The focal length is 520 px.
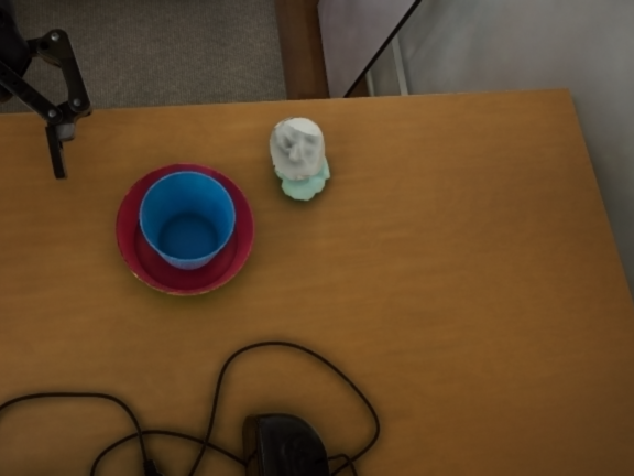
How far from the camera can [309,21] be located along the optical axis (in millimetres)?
1484

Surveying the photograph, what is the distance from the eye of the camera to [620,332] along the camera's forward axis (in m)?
0.585

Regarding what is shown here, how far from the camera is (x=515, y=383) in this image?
54.1 cm

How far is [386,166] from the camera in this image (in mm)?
571

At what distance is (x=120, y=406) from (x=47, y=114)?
25.2 centimetres

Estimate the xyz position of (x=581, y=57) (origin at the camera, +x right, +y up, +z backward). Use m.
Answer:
(0.370, 0.252, -0.752)

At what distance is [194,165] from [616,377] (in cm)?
48.9

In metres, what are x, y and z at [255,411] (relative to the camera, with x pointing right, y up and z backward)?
(-0.056, -0.158, -0.475)

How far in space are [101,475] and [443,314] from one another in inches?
13.82

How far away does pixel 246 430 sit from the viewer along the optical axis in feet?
1.499

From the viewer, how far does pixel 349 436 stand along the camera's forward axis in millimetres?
489

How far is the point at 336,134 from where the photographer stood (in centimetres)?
56.7

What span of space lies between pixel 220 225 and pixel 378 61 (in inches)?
42.61

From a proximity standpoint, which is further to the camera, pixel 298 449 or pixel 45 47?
pixel 298 449

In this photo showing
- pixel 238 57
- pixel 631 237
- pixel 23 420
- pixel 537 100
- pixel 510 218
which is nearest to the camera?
pixel 23 420

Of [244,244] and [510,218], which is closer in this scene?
[244,244]

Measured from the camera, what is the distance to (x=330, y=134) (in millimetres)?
565
